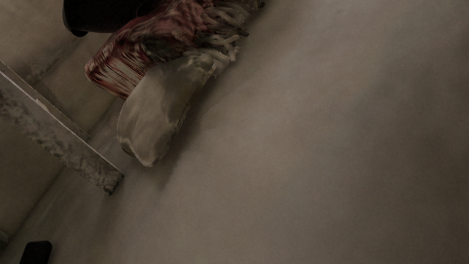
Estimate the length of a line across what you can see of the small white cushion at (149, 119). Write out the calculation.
Physical size: about 13.5 cm
Opposite edges: (129, 155), (187, 55)
Size in the image = sqrt((187 - 129)^2 + (155 - 55)^2) = 116 px
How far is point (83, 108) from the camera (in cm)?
57.8
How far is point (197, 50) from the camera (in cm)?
27.9
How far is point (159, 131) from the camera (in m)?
0.247
